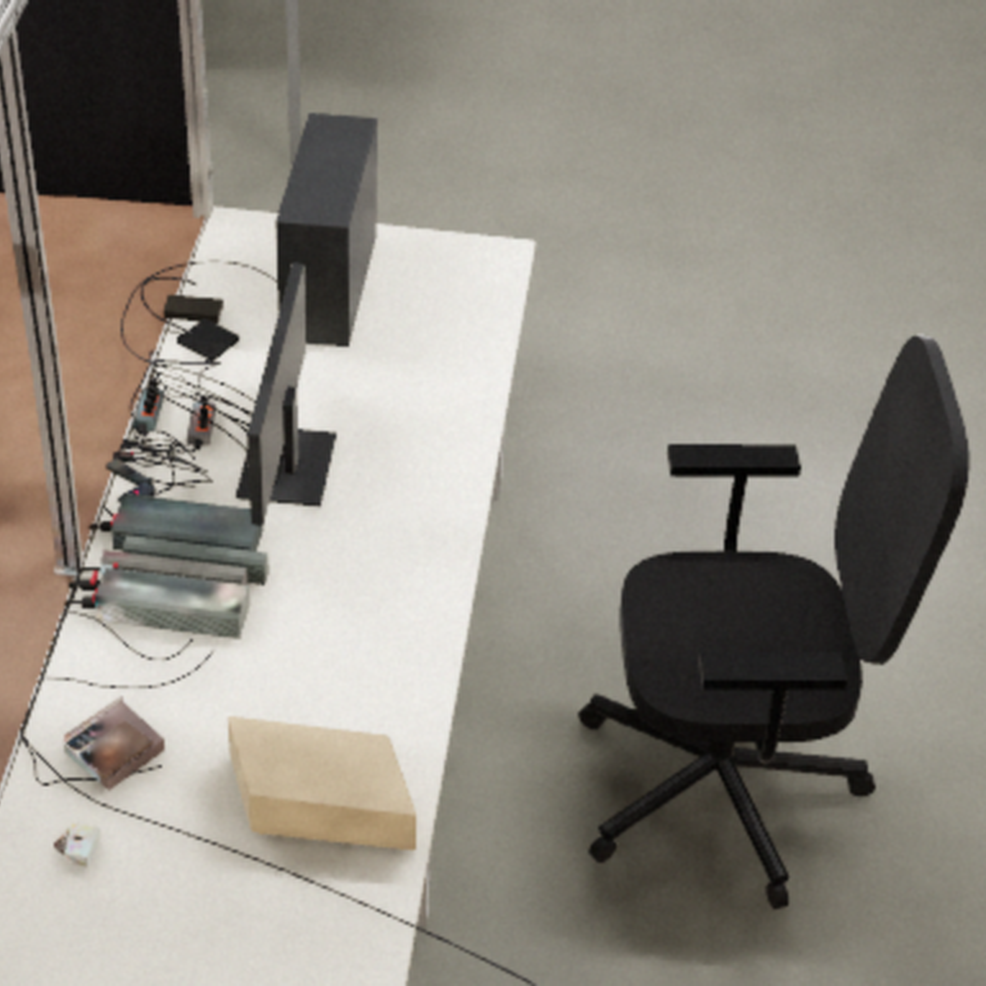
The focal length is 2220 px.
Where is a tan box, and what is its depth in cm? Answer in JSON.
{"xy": [360, 784], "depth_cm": 368.2}
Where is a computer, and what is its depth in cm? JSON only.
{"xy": [337, 214], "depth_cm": 450.9}
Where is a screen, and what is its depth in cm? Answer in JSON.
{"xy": [286, 363], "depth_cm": 426.3}
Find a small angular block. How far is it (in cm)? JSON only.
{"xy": [86, 838], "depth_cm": 367.7}
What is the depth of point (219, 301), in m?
4.764
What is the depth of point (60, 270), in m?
4.878
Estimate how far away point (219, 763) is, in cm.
383.5
